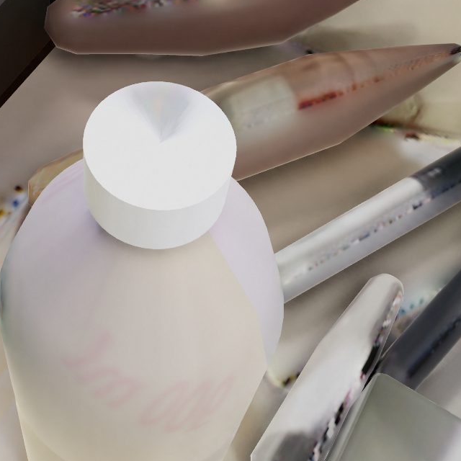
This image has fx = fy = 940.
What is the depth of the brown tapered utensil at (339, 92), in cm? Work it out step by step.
Real size ~ 4.1 cm
Endpoints: (325, 52), (354, 133)
Size in the image = sqrt((354 - 325)**2 + (133 - 52)**2) = 86 px
Distance = focal length * real size / size in the image = 940 * 4.1 / 86 = 44.8 cm
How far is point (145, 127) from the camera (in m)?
0.185
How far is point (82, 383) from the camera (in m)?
0.217
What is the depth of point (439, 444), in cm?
33.9
